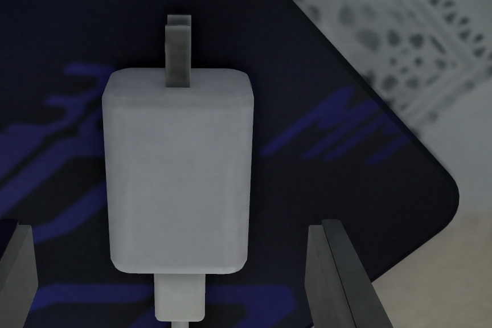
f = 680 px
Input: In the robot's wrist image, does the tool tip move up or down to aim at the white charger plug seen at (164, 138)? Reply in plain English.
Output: Needs to go up.
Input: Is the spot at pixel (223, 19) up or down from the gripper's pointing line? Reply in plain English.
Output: Move up.
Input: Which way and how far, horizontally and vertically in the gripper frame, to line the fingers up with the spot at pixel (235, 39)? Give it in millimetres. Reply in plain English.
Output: It's 17 millimeters right and 40 millimeters up.
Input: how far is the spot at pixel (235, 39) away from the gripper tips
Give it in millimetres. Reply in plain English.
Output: 66 millimeters in a straight line.
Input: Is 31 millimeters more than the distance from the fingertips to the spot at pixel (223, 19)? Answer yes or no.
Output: No.
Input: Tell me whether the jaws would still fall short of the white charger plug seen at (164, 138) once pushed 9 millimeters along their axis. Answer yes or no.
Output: Yes.
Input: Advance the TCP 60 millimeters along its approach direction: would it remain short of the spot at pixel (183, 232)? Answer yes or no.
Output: No.
